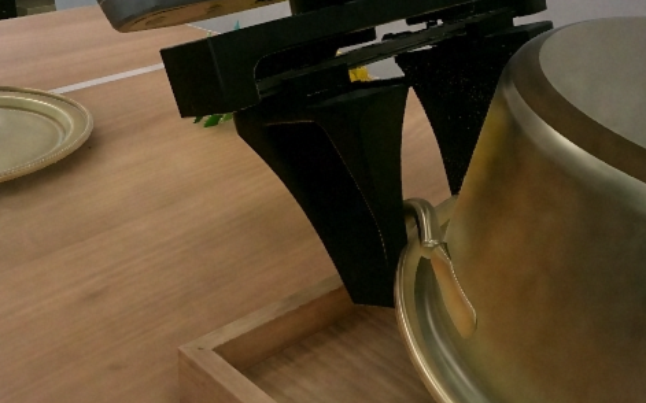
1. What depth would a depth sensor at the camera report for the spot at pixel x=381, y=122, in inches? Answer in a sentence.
The camera is separated from the spot at pixel x=381, y=122 by 8.1 inches.
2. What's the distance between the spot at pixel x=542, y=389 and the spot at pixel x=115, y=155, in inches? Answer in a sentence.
A straight line from the spot at pixel x=542, y=389 to the spot at pixel x=115, y=155 would be 13.0 inches long.
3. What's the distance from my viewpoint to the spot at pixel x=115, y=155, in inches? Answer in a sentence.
The z-distance from the camera to the spot at pixel x=115, y=155 is 17.3 inches.
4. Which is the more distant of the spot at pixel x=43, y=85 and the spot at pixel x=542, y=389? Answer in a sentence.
Looking at the spot at pixel x=43, y=85 and the spot at pixel x=542, y=389, the one further back is the spot at pixel x=43, y=85.
